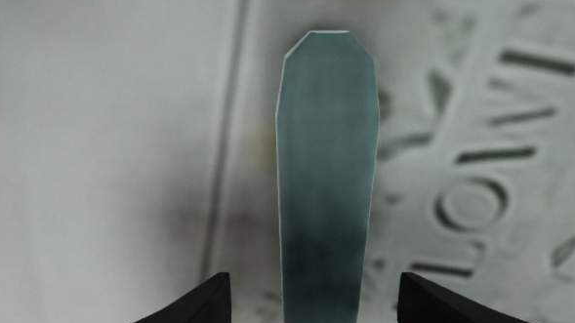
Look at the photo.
> What depth does the camera see the grey blue scrubbing brush at (335,160) at?
9.2 centimetres
> In this picture, how far from the camera is the spot at pixel (311,163)?
9.2 centimetres
> How much distance separates the camera from the spot at pixel (303,236)?
9.9 centimetres
> Tell me the distance between the camera and the spot at pixel (298,266).
10.2 centimetres
